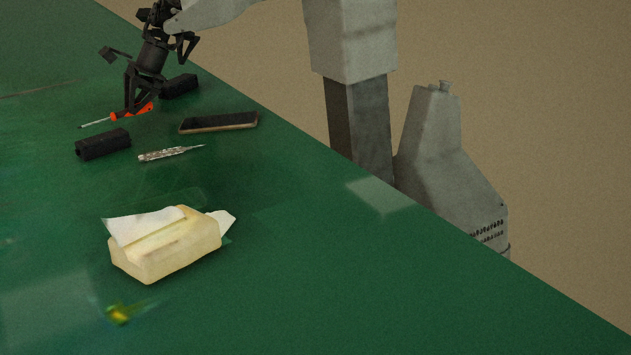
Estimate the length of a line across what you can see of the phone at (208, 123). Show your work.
Physical span ≈ 17.1 cm
Edge pixels: (179, 126), (258, 118)
Span in the image = √((258 - 179)² + (126 - 118)²) = 79 px
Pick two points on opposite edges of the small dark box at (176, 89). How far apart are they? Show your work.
Physical span ≈ 11.0 cm
Edge pixels: (158, 96), (198, 83)
Span in the image = √((198 - 158)² + (96 - 83)²) = 42 px
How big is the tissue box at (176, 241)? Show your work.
Physical span ≈ 16.6 cm
Edge pixels: (110, 254), (220, 234)
Span in the image = √((220 - 110)² + (254 - 234)²) = 112 px
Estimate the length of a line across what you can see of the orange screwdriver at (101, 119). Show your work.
Physical span ≈ 11.0 cm
Edge pixels: (77, 127), (128, 111)
Span in the image = √((128 - 77)² + (127 - 111)²) = 53 px
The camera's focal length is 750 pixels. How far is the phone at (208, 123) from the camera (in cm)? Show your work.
Depth = focal length · physical span / span in the image = 750 · 17.1 / 79 = 162.3 cm
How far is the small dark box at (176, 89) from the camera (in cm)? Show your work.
Depth = focal length · physical span / span in the image = 750 · 11.0 / 42 = 196.4 cm
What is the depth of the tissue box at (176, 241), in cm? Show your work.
Depth = focal length · physical span / span in the image = 750 · 16.6 / 112 = 111.2 cm
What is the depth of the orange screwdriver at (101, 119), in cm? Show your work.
Depth = focal length · physical span / span in the image = 750 · 11.0 / 53 = 155.7 cm
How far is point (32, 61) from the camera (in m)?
2.29
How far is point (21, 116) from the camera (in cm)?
183.1
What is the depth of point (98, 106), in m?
1.83
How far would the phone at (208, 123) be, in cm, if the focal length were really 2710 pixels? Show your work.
Depth = focal length · physical span / span in the image = 2710 · 17.1 / 79 = 586.6 cm
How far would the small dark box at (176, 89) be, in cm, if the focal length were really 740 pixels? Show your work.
Depth = focal length · physical span / span in the image = 740 · 11.0 / 42 = 193.8 cm
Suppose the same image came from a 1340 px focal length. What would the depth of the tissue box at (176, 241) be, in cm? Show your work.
Depth = focal length · physical span / span in the image = 1340 · 16.6 / 112 = 198.6 cm
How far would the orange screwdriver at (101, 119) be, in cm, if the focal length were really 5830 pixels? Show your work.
Depth = focal length · physical span / span in the image = 5830 · 11.0 / 53 = 1210.0 cm
